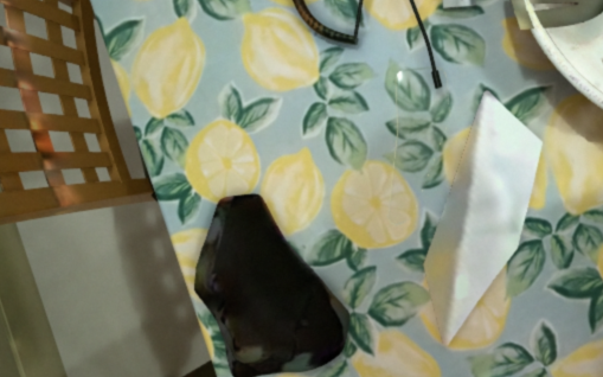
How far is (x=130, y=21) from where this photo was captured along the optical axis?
0.516 metres

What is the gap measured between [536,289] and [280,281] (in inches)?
8.82

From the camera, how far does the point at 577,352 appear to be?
41.2 centimetres

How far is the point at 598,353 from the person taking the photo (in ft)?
1.337

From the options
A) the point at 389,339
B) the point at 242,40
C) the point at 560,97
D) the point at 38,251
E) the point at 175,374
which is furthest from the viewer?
the point at 38,251

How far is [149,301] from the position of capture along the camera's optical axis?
1350 mm

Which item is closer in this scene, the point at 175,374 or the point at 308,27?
the point at 308,27

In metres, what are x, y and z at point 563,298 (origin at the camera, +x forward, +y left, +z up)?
(0.414, -0.225, -0.094)

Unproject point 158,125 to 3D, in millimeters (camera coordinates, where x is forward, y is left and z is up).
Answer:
(510, 139, 62)

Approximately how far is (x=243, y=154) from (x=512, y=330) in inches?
11.50

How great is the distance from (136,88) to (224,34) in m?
0.104

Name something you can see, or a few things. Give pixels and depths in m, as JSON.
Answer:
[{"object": "white paper", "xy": [453, 255], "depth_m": 0.435}]

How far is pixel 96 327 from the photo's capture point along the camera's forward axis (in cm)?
139.1

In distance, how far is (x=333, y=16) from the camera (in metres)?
0.462

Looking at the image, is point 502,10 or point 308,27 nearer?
point 502,10

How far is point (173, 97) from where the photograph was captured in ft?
1.658

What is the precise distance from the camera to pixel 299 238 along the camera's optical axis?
475mm

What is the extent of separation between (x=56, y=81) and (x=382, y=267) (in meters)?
0.550
